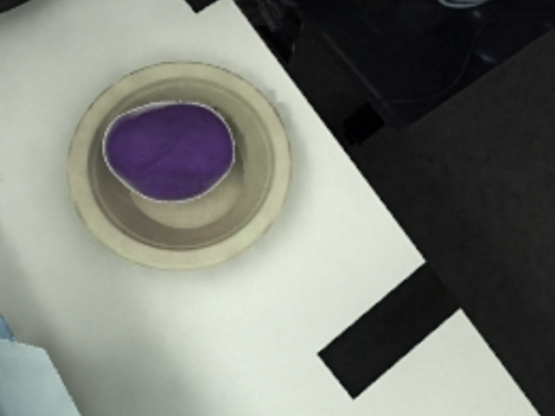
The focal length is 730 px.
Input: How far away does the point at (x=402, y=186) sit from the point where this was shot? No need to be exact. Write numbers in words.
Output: Fifty-six inches
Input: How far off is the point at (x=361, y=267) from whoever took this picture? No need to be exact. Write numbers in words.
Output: Twenty-two inches
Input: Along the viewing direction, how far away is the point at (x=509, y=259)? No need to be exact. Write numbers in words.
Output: Fifty-five inches
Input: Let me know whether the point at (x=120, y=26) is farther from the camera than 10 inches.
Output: Yes
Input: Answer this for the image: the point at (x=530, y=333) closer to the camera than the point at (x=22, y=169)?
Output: No
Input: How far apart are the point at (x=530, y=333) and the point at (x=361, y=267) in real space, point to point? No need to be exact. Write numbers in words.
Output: Thirty-seven inches
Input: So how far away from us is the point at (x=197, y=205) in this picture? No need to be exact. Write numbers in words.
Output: Twenty-two inches
